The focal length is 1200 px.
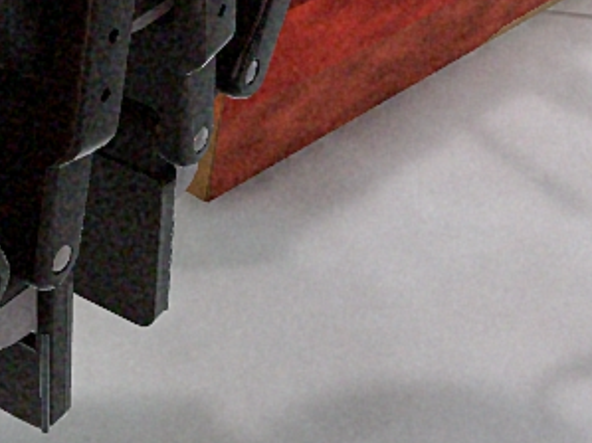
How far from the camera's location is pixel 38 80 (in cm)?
17.8

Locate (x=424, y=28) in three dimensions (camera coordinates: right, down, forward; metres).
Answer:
(0.048, -0.072, 0.457)

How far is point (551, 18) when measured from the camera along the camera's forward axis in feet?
1.769

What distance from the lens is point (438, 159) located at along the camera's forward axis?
0.436m

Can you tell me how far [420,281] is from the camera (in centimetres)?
37.8

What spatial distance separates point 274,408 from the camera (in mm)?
324

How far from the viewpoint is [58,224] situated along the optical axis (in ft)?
0.596

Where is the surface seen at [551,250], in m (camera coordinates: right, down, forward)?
(0.083, 0.010, 0.401)

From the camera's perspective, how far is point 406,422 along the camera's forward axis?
0.328m

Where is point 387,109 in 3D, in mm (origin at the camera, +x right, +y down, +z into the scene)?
(34, -42, 459)

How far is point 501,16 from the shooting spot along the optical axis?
510 mm

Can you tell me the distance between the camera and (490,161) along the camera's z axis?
1.443 feet
